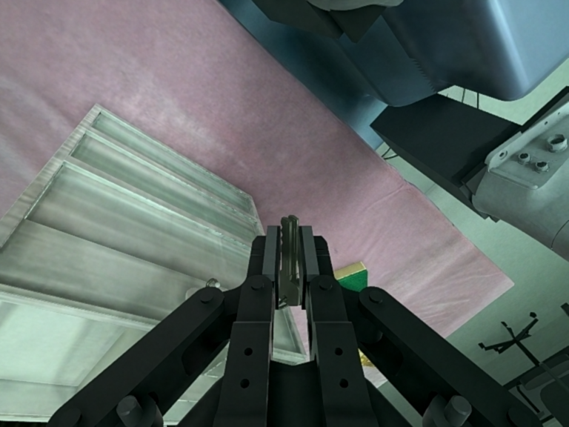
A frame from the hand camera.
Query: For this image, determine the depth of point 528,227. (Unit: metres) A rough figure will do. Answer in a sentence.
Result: The camera sees point 528,227 at a depth of 0.47 metres.
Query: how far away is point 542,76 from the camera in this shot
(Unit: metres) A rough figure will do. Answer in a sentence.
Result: Point 542,76 lies at roughly 0.40 metres from the camera.
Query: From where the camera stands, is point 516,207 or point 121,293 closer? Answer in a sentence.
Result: Of point 516,207 and point 121,293, the lower depth value goes to point 121,293.
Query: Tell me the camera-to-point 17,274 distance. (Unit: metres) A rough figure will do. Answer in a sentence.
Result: The camera is separated from point 17,274 by 0.14 metres.
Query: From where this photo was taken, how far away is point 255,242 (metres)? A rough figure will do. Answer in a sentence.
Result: The camera sees point 255,242 at a depth of 0.14 metres.
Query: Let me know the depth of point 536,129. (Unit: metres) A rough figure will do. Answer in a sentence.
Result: From where the picture was taken, point 536,129 is about 0.48 metres away.
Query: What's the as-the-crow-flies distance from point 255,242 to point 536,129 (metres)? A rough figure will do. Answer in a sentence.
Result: The direct distance between point 255,242 and point 536,129 works out to 0.56 metres.
